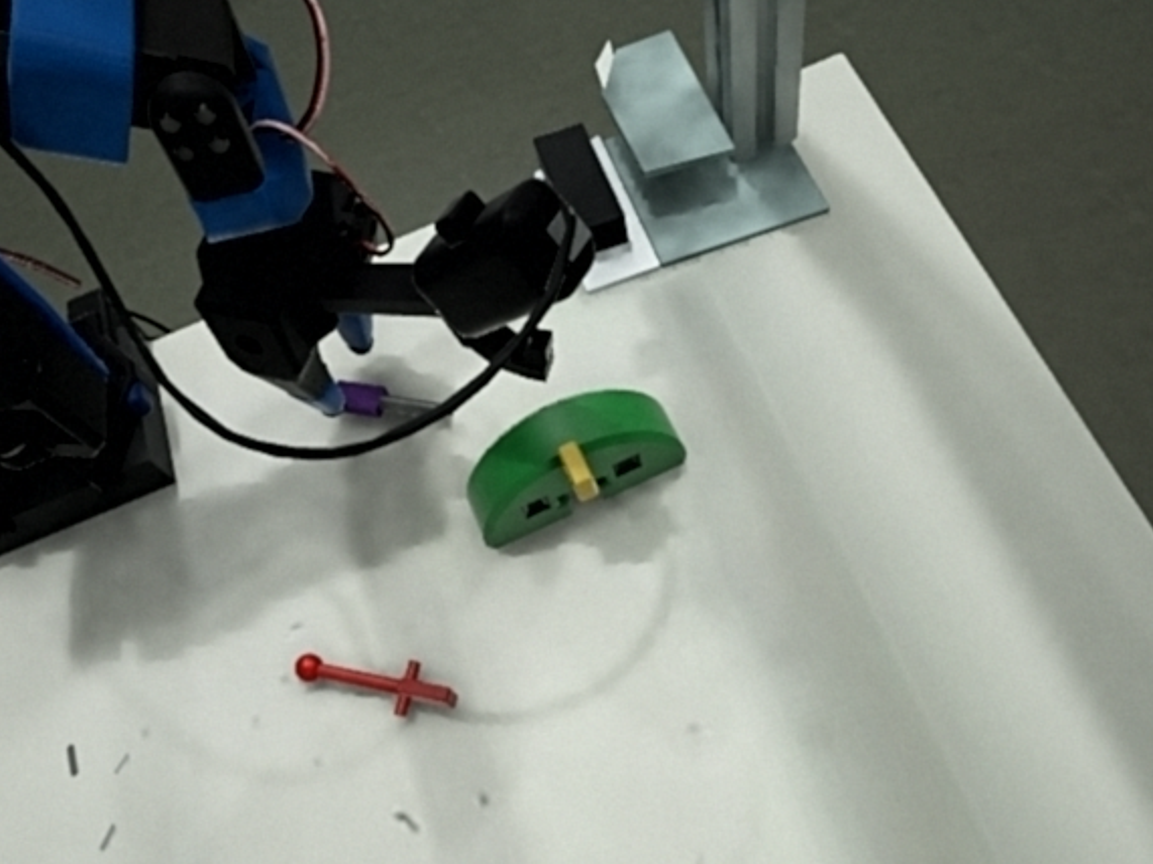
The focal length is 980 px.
### How long would the green half disc be if I held it up to a ruler? Roughly is fine.
8 centimeters.

### Straight-line distance, the red tapper @ [416, 691] to the green half disc @ [624, 430]? Roughly is fine.
12 centimeters.

### What's the green half disc's width? Roughly is fine.
4 centimeters.

